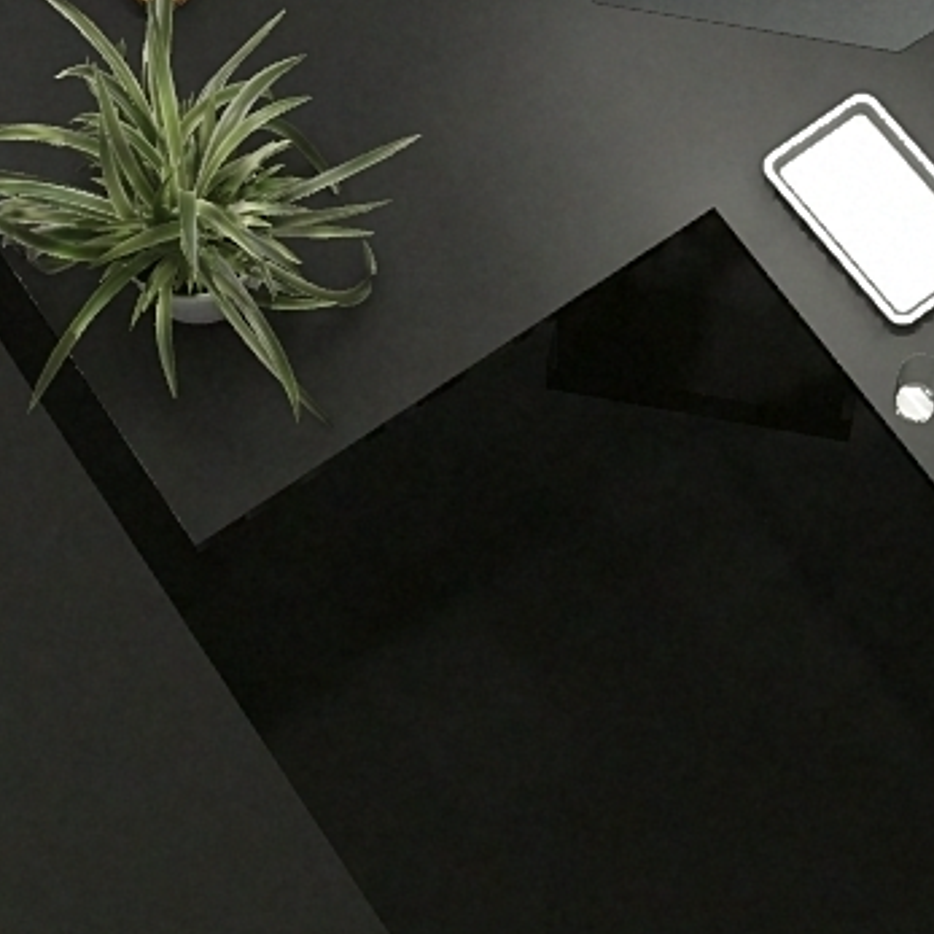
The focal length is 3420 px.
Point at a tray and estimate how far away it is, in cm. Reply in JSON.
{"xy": [905, 273], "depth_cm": 392.6}
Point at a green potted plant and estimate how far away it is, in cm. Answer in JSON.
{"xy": [162, 173], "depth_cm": 377.1}
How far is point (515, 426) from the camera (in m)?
4.681
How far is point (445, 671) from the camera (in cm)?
453.1
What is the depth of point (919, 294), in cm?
391.5
